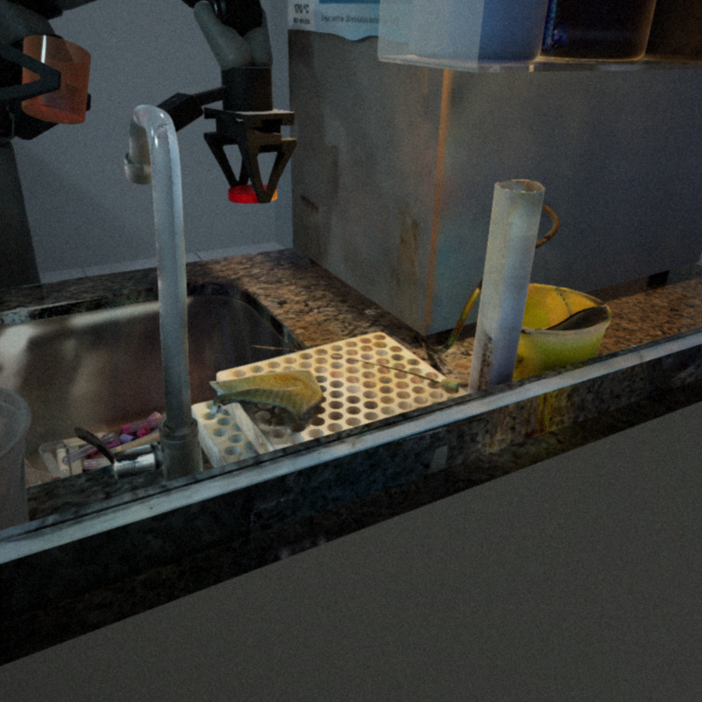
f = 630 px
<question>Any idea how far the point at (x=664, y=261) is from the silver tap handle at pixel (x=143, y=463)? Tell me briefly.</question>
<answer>About 770 mm.</answer>
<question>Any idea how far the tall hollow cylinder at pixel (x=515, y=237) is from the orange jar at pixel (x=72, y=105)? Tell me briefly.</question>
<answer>About 391 mm.</answer>
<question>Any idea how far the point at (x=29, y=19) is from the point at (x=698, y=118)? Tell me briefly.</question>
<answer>About 930 mm.</answer>
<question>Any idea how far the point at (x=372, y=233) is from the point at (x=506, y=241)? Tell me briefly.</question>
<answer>About 298 mm.</answer>
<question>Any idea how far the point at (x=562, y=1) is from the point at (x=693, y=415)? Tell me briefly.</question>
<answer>About 439 mm.</answer>
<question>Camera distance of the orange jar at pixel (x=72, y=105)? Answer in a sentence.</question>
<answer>The camera is 543 mm from the orange jar at pixel (x=72, y=105).</answer>
